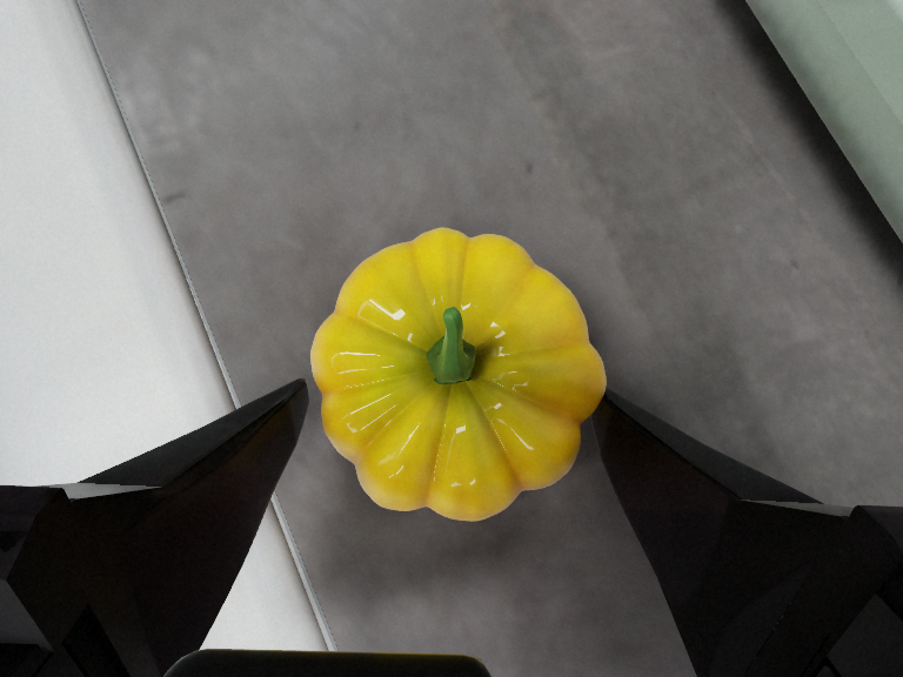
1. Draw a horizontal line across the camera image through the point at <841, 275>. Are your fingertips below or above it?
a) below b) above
a) below
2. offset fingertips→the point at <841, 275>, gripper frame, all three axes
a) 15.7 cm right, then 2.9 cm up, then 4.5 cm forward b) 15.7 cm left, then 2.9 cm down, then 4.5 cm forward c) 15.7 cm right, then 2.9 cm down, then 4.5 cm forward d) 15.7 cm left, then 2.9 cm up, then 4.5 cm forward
a) 15.7 cm right, then 2.9 cm up, then 4.5 cm forward
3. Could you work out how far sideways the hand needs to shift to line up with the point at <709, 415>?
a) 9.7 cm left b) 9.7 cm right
b) 9.7 cm right
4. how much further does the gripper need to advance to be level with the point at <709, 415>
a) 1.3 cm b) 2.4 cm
a) 1.3 cm
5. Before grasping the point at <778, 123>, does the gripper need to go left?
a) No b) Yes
a) No
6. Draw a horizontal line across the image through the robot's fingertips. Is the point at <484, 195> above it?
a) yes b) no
a) yes
